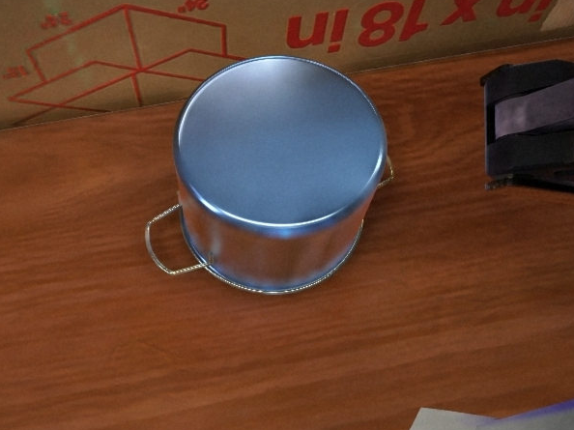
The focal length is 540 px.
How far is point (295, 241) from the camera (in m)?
0.21
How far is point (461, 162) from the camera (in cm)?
29.4
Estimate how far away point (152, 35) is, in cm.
27.9
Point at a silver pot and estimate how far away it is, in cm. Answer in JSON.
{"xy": [291, 213], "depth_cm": 20.7}
